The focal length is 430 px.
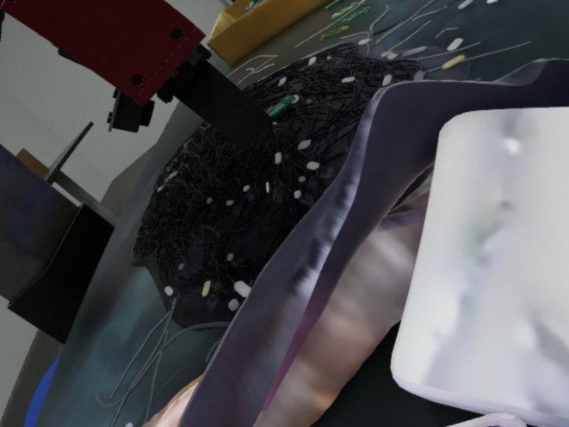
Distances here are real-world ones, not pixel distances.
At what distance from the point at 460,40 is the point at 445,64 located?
0.110 feet

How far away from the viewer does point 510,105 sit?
0.14m

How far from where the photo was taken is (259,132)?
271 millimetres

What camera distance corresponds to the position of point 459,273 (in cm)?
11.9

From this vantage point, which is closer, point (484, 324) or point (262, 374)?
point (484, 324)

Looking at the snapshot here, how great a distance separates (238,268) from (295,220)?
0.04m

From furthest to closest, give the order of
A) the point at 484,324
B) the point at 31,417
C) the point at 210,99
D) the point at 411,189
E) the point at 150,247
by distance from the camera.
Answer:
1. the point at 31,417
2. the point at 150,247
3. the point at 210,99
4. the point at 411,189
5. the point at 484,324

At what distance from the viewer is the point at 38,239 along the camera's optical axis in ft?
1.75

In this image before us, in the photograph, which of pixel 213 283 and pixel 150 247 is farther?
pixel 150 247

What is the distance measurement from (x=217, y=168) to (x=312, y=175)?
121mm

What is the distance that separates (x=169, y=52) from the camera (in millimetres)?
177

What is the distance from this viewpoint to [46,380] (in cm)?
108.6

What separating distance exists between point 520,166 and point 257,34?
0.60m

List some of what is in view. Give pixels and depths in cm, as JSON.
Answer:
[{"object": "dark curved strap", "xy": [211, 416], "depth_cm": 14.2}]

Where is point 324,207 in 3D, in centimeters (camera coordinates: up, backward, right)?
(0.2, -13.9, 1.3)

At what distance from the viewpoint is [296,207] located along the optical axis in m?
0.26

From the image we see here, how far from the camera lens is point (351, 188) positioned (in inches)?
5.31

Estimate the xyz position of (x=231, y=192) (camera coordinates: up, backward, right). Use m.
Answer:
(0.016, -0.311, -0.038)
